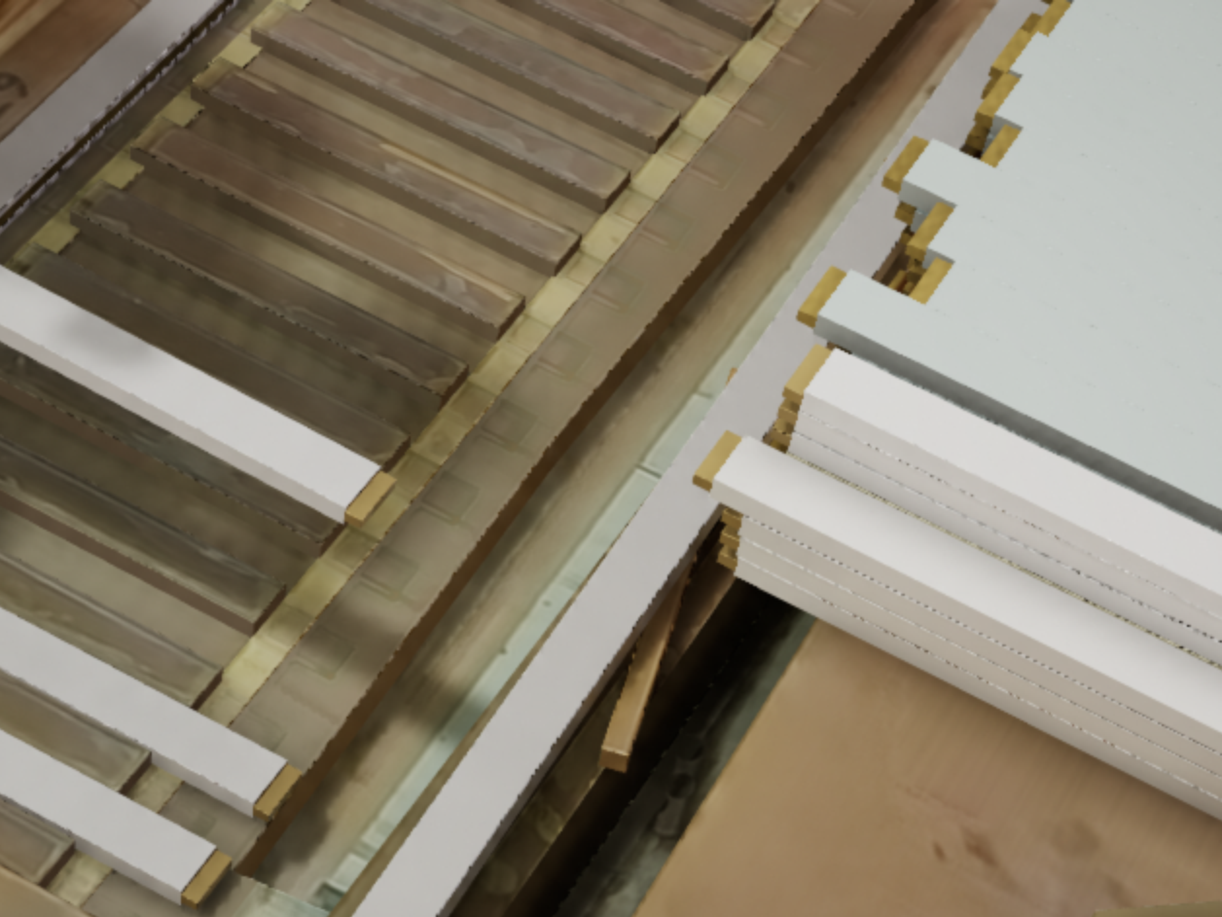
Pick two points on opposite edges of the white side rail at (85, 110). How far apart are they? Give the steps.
Physical span ≈ 2.6 cm
Edge pixels: (60, 85), (105, 131)
Span in the image = √((105 - 60)² + (131 - 85)²) = 64 px
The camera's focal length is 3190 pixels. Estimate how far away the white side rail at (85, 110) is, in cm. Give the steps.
Depth = focal length · physical span / span in the image = 3190 · 2.6 / 64 = 129.6 cm
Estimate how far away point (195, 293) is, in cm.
129.7
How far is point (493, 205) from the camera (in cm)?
134.2
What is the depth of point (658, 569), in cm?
112.2
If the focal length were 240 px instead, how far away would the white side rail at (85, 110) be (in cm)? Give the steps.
Depth = focal length · physical span / span in the image = 240 · 2.6 / 64 = 9.8 cm
